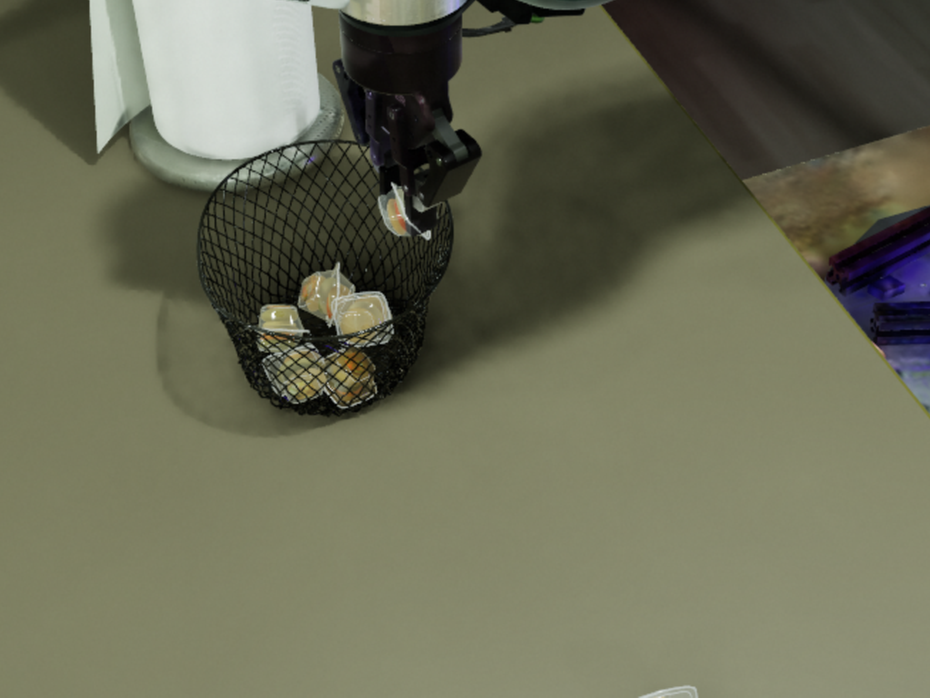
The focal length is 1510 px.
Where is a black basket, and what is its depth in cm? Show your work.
Position in the image: (430, 285)
Edge pixels: (197, 237), (427, 308)
Apparent size = sqrt((427 - 197)^2 + (308 - 237)^2) = 241 px
True size: about 17.0 cm
Depth = focal length * true size / apparent size = 1510 * 17.0 / 241 = 106.5 cm
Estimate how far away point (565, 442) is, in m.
1.014
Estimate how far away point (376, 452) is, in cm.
100.8
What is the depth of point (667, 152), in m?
1.252
